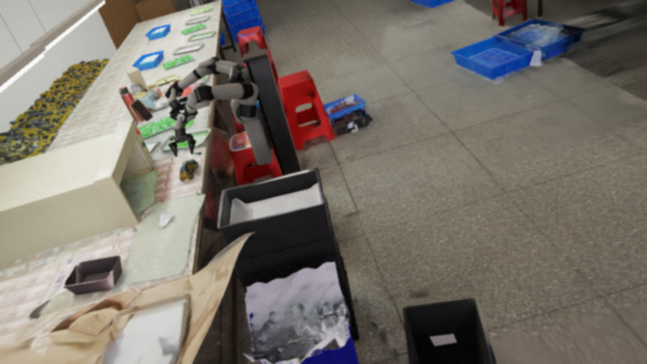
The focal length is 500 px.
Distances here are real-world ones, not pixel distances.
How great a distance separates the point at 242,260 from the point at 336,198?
1.480m

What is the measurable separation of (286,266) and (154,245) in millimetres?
598

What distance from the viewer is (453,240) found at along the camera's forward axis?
2.868 meters

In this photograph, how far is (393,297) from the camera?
260.9cm

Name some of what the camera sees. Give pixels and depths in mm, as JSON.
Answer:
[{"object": "lined crate", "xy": [311, 302], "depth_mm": 1888}, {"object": "black crate", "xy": [308, 248], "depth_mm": 2116}, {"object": "beige box", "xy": [93, 190], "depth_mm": 2280}, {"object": "dark bin", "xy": [104, 275], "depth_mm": 2103}, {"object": "crumpled brown paper", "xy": [104, 308], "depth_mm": 1865}]

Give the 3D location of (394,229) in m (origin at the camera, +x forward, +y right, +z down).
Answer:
(3.073, 0.442, 0.295)

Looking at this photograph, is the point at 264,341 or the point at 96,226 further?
the point at 96,226

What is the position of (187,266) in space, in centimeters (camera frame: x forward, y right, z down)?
(202.7, -55.7, 34.7)

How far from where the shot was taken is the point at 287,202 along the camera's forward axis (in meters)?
2.221

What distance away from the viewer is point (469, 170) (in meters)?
3.421

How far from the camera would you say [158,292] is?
6.274 feet

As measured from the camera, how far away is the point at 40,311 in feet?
6.590

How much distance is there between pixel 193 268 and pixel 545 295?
1.660 meters

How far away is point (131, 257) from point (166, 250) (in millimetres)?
166

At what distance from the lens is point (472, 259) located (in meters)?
2.710

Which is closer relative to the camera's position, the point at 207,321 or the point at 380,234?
the point at 207,321

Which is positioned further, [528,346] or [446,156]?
[446,156]

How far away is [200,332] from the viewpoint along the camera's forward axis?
1.616 meters
